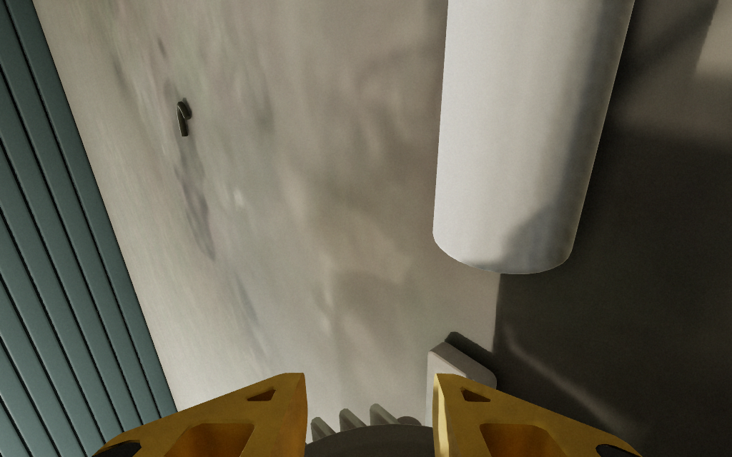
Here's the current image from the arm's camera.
The gripper needs to line up with the white cylinder; what side-to-side move does that take?
=> It comes to 3.7 centimetres right.
The gripper needs to line up with point column 661, row 326; what side-to-side move does that take?
=> It comes to 8.8 centimetres right.
The gripper needs to line up with point column 652, row 210; what side-to-side move does that take?
=> It comes to 8.0 centimetres right.
The gripper needs to line up with point column 534, row 320; what side-to-side move does that take?
=> It comes to 6.4 centimetres right.
What up/down adjustment of the end effector, in its own frame, centers it on the white cylinder?
=> A correction of 5.0 centimetres up.
Need the vertical delta between the gripper's pointing axis and point column 652, row 210 in gripper coordinates.
=> You need 2.6 centimetres up.
Given the gripper's current pointing direction, how far ahead of the fingertips is the white cylinder?
=> Approx. 3.1 centimetres.
